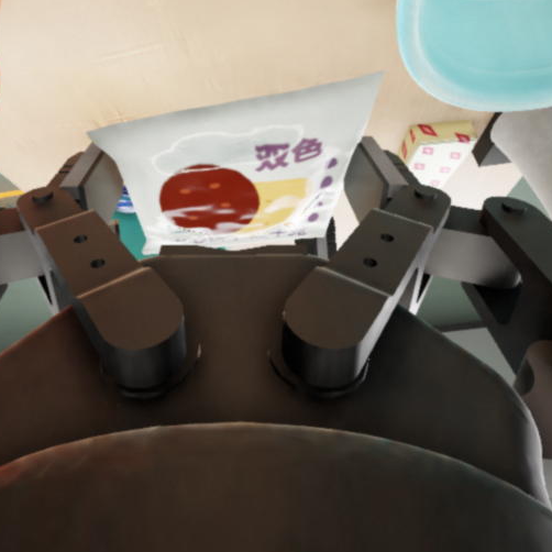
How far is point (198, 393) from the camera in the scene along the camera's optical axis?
66mm

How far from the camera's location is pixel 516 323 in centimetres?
9.9

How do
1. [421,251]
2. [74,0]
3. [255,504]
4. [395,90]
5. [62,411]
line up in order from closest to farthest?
[255,504], [62,411], [421,251], [74,0], [395,90]

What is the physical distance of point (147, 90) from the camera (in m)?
0.36

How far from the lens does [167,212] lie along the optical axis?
0.488 ft

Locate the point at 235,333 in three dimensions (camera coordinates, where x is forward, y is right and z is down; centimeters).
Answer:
(7.4, -0.7, 0.8)

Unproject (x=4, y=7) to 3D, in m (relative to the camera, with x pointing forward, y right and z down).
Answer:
(0.255, -0.198, -0.193)

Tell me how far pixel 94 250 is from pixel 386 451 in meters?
0.06

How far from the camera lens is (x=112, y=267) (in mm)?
74

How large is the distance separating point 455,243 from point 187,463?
0.309 feet

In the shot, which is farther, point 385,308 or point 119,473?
point 385,308

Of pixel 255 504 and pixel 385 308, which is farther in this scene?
pixel 385 308

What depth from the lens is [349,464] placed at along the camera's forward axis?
0.106 ft

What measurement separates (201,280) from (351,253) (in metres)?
0.03

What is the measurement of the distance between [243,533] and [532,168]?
49.5cm

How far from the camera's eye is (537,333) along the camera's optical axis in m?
0.09

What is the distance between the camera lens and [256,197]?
14.5cm
